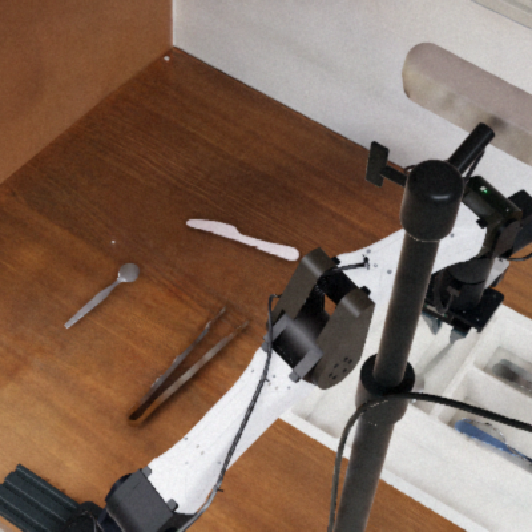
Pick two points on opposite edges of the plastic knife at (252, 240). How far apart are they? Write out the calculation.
Real span ≈ 17.2 cm
Edge pixels: (191, 219), (299, 256)
Apparent span = sqrt((299 - 191)^2 + (256 - 219)^2) = 114 px
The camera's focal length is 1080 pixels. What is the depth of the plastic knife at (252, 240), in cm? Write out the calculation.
Distance = focal length * real span / apparent span = 1080 * 17.2 / 114 = 162.9 cm
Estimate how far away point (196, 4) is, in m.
1.752
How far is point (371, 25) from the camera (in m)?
1.574
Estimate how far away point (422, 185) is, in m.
0.492
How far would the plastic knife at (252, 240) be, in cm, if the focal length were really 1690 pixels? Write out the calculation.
Distance = focal length * real span / apparent span = 1690 * 17.2 / 114 = 255.0 cm
